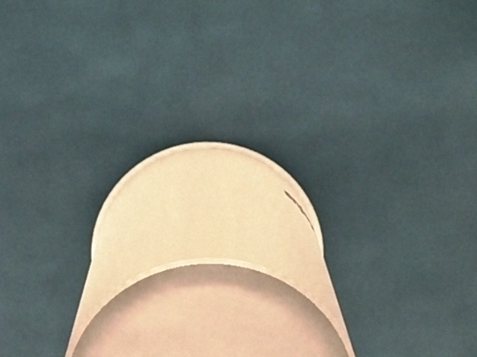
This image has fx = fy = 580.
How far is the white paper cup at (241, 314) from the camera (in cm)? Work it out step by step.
Real size ≈ 4.6 cm
Edges: (76, 314), (341, 314)
Apparent size = 341 − 76 = 265 px
Depth = focal length × real size ÷ apparent size = 580 × 4.6 ÷ 265 = 10.1 cm
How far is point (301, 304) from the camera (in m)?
0.10
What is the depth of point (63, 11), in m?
0.18
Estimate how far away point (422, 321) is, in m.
0.19
